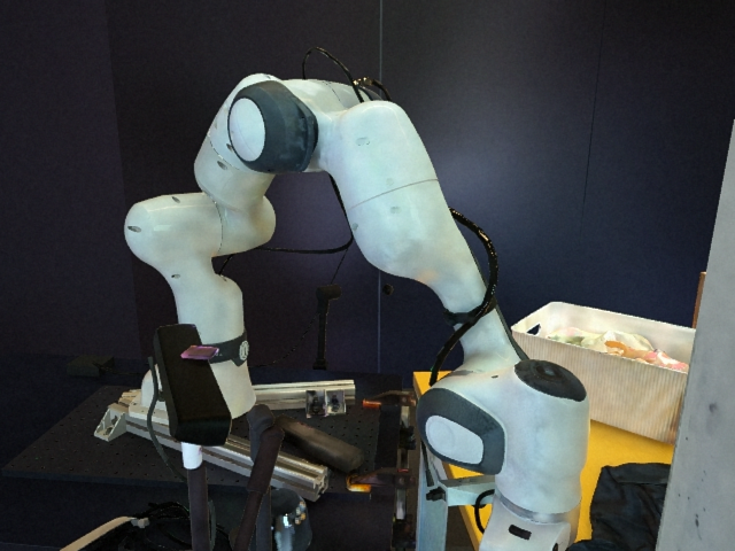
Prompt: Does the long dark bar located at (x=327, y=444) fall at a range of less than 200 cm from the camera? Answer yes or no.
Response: Yes

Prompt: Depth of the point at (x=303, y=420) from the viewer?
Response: Approx. 104.0 cm

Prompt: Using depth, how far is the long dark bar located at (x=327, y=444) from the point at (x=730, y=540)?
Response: Approx. 67.4 cm

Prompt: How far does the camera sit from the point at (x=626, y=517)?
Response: Approx. 85.0 cm

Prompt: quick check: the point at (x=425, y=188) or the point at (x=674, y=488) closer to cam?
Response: The point at (x=674, y=488)

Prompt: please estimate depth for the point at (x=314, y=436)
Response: Approx. 93.6 cm

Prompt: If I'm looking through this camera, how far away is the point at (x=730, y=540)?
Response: Approx. 31.5 cm

